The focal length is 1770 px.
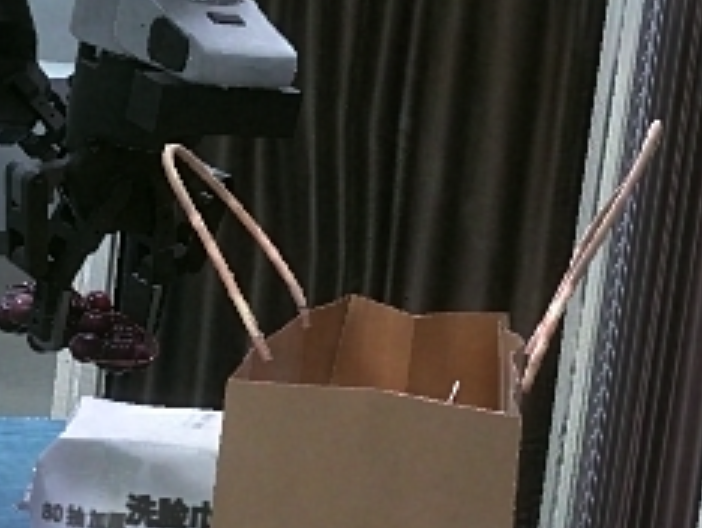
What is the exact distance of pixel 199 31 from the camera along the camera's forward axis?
87.3cm

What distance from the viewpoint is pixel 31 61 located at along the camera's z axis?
42.47 inches

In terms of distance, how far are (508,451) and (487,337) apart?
7.43 inches

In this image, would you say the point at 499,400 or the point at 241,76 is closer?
the point at 499,400

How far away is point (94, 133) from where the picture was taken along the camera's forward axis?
925 millimetres

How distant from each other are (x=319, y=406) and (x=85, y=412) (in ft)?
1.931

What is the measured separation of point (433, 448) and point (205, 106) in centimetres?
30.8

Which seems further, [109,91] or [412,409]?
[109,91]

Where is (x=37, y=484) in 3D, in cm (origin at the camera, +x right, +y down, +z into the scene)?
(-20.2, 14.2, 114.6)

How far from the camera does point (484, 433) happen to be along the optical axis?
62.6 cm

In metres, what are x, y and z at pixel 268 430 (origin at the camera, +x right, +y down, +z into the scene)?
(-0.029, 0.059, 0.631)

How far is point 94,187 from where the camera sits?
942 millimetres

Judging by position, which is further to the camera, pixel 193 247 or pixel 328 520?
pixel 193 247

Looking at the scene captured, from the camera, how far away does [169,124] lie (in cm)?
87.4

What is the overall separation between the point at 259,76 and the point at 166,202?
11.4 centimetres

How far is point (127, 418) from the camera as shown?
117.9 cm

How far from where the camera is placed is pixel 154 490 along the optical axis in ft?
3.719
